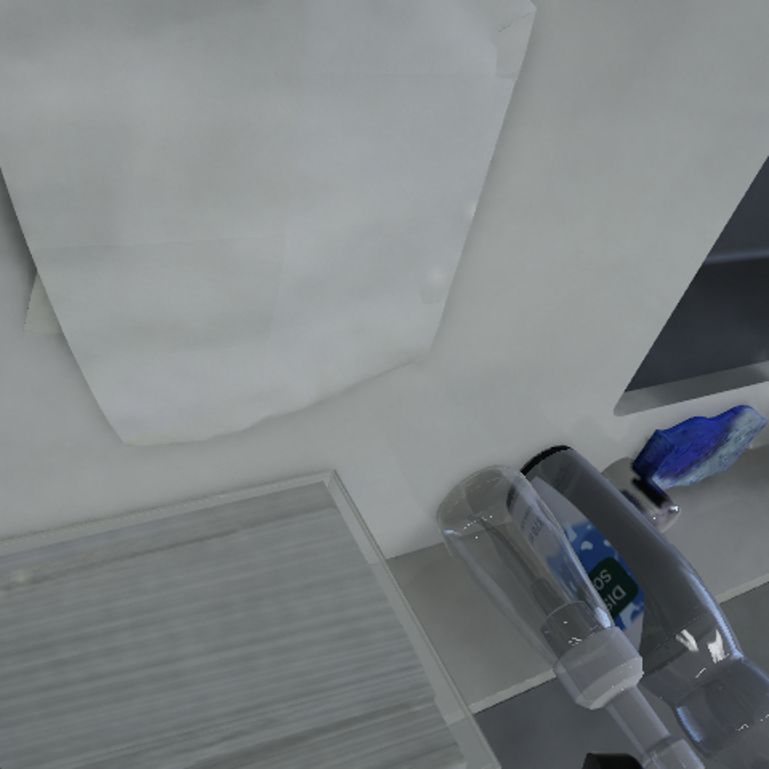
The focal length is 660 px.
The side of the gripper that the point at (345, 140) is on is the right.
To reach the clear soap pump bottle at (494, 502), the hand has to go right.
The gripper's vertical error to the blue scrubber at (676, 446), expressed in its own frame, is 7 in down.
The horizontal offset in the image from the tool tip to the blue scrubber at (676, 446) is 10 in to the right.
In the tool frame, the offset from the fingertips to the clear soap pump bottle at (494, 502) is 4 in to the right, 6 in down and 9 in forward.
